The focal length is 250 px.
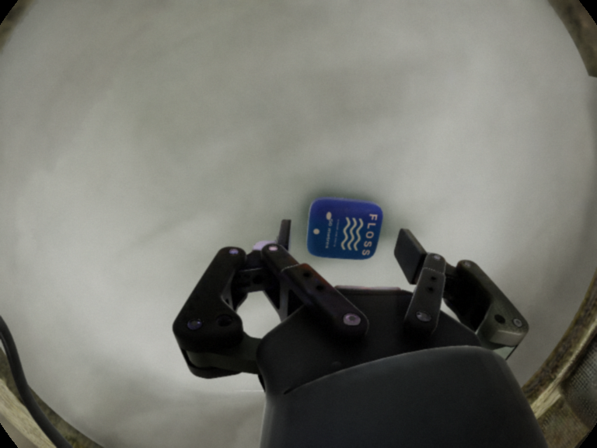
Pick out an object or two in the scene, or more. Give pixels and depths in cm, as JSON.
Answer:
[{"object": "blue dental floss container", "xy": [345, 229], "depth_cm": 16.8}]

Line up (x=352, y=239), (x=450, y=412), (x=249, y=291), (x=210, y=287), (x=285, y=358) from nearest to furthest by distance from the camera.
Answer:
(x=450, y=412) < (x=285, y=358) < (x=210, y=287) < (x=249, y=291) < (x=352, y=239)

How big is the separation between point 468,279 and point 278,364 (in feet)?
0.340

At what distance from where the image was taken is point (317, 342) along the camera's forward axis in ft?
0.234

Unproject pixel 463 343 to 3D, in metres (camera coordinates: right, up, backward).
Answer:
(0.059, -0.042, -0.067)

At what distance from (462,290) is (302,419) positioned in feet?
0.387

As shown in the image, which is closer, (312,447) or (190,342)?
(312,447)

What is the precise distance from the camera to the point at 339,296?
0.274ft

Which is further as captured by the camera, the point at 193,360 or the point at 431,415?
the point at 193,360

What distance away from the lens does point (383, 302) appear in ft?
0.295

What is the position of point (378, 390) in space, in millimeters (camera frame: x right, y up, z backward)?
(14, -29, -35)

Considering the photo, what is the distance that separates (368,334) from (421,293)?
0.028 m

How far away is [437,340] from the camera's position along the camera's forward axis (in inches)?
2.76

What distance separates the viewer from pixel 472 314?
0.098m

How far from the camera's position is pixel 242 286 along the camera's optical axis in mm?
117

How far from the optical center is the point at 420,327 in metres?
0.069

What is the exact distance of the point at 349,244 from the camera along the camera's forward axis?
172 millimetres

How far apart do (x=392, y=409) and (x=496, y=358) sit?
0.093 ft
